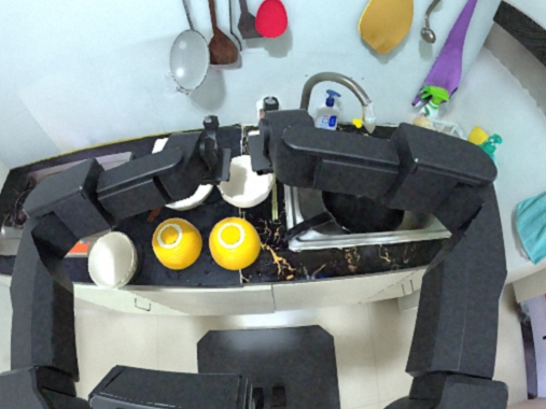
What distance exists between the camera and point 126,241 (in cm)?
66.2

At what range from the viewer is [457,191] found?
300 millimetres

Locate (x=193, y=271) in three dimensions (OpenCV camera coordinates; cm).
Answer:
(-21.0, 17.3, 64.7)

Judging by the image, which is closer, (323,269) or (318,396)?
(323,269)

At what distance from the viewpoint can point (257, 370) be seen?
94.9 cm

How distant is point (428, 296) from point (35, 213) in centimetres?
56.7

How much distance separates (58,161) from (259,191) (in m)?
0.957

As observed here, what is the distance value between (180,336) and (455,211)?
55.08 inches

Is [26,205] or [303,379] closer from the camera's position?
[26,205]

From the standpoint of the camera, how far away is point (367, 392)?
1062 mm

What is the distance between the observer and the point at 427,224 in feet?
2.571

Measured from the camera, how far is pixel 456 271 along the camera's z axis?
217mm

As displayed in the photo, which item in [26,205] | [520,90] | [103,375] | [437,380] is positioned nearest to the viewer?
[437,380]

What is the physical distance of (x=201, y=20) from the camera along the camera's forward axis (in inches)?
21.50

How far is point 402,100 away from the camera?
79.3 centimetres

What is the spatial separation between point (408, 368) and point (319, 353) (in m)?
0.911

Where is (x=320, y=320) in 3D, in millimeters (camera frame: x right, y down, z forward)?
(247, 614, 1279)
